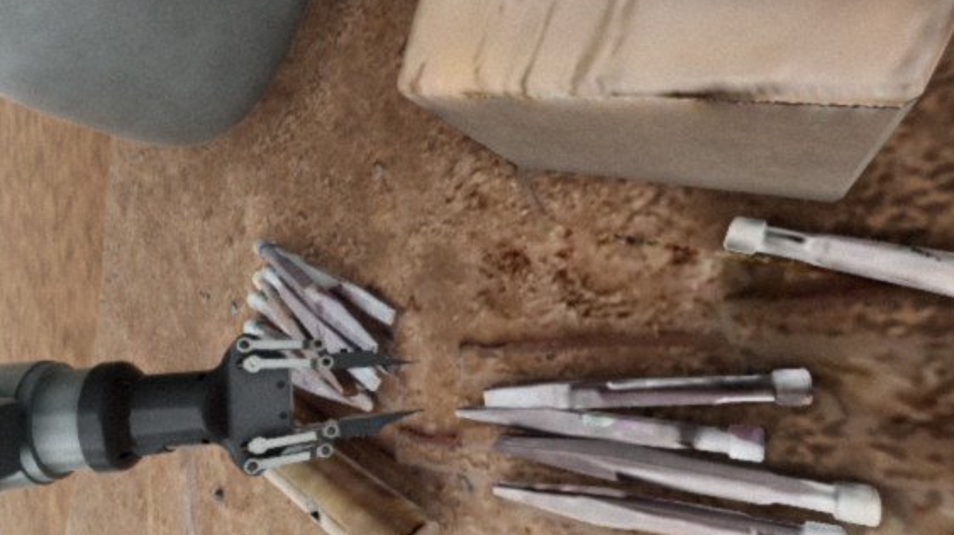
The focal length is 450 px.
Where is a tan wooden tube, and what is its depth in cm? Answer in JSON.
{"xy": [370, 510], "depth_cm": 37.8}
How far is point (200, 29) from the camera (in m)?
0.371
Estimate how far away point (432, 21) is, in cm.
22.1
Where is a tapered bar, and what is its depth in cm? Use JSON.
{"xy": [553, 500], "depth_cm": 32.4}
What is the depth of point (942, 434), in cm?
22.4
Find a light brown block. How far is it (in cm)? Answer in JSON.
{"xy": [739, 58], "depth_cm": 15.3}
